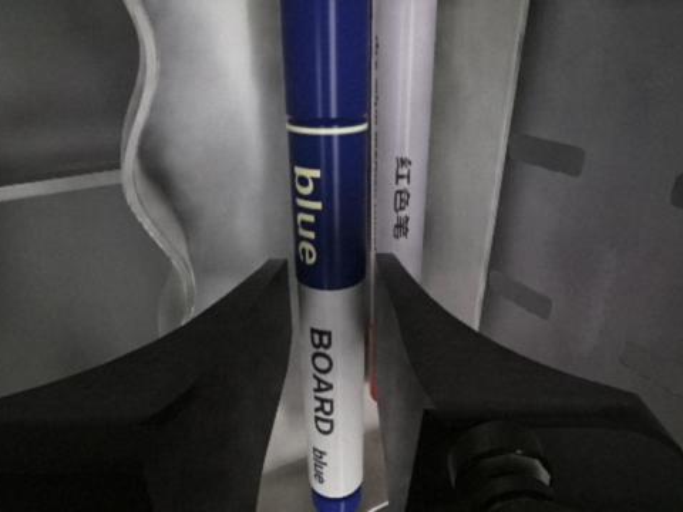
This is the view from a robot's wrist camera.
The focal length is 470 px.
(1) Please report the distance between the lens and the surface at (x=343, y=108). Round it. Don't use digits.
Solution: eight centimetres
(2) How far away from the viewer does the blue marker at (x=332, y=316) sit? Round it. Don't use digits.
Solution: ten centimetres
(3) Please tell me the depth of the surface at (x=659, y=279) as seen from the camera. Round it. Don't use digits.
Solution: ten centimetres
